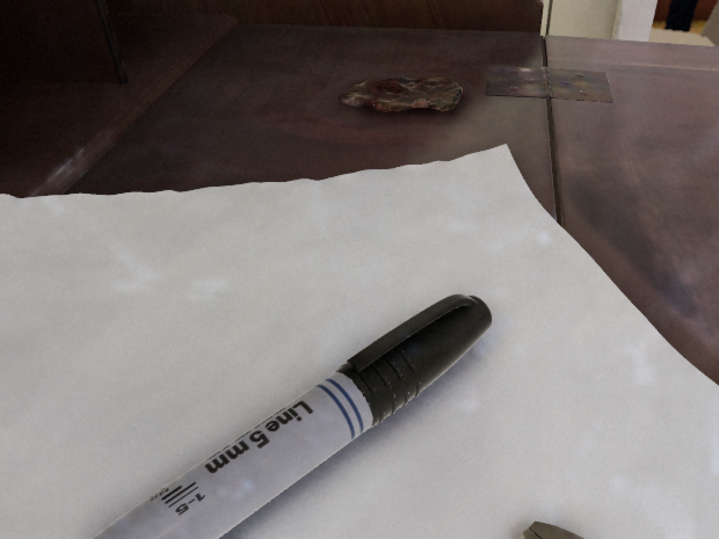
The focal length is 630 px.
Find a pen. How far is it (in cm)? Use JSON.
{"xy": [254, 475], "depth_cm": 15.1}
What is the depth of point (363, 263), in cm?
23.9
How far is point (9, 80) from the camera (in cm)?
37.2
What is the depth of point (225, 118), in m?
0.341
